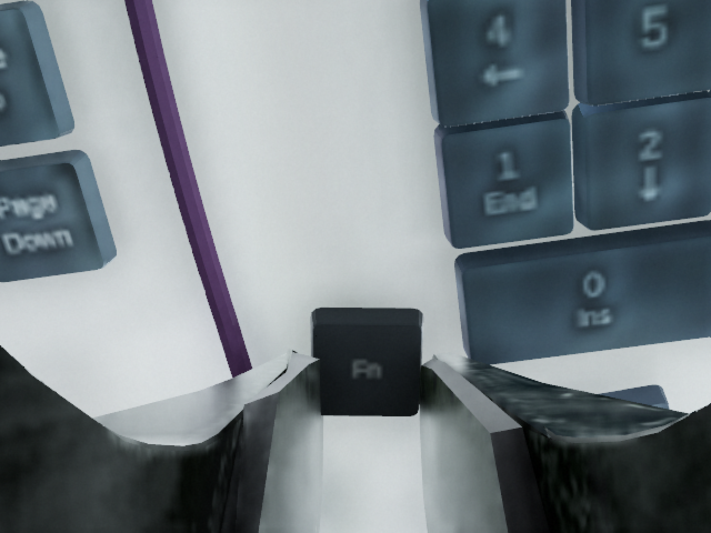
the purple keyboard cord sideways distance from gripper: 0.024 metres left
